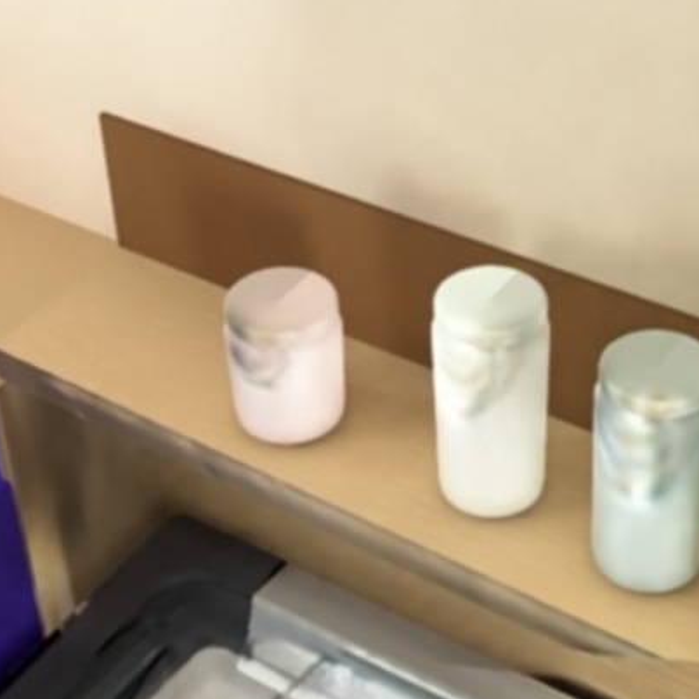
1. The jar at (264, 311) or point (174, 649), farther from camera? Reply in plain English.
Point (174, 649) is the farther one.
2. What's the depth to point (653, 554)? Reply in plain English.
Depth: 1.22 m.
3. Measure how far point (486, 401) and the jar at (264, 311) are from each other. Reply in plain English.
That's roughly 0.18 m.
